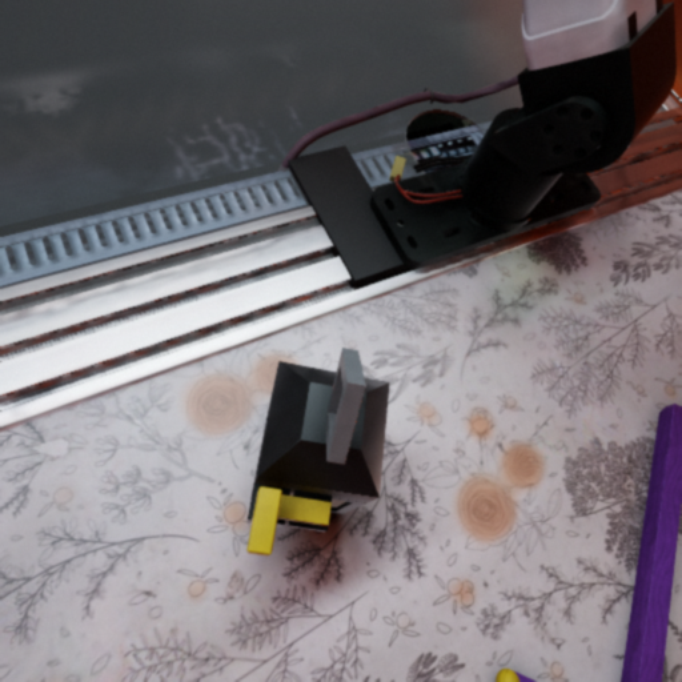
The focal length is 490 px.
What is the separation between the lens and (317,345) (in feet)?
1.111

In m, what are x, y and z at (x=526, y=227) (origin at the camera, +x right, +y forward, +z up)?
(0.151, 0.401, 0.093)

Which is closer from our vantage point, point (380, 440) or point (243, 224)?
point (380, 440)

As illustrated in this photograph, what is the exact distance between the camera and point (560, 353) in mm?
375

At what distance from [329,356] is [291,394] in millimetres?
116

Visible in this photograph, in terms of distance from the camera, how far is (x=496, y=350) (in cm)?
36.5

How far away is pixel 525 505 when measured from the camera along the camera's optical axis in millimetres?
321

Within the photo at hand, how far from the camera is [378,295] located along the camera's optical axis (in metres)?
0.360

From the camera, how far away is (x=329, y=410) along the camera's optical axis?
8.29 inches

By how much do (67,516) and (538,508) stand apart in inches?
11.16

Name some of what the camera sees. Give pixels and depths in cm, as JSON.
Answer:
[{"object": "pole", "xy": [664, 545], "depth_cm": 31.3}, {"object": "lantern", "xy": [311, 446], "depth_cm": 20.8}]

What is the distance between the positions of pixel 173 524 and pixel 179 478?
25 millimetres

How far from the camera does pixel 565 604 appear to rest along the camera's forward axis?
0.301 metres

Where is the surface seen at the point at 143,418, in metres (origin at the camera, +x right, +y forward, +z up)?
(-0.119, 0.297, -0.047)

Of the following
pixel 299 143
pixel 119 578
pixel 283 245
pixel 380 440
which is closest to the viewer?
pixel 380 440

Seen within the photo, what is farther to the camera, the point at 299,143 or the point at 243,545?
the point at 299,143

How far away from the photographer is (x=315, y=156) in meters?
0.397

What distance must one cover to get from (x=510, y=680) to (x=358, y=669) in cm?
8.2
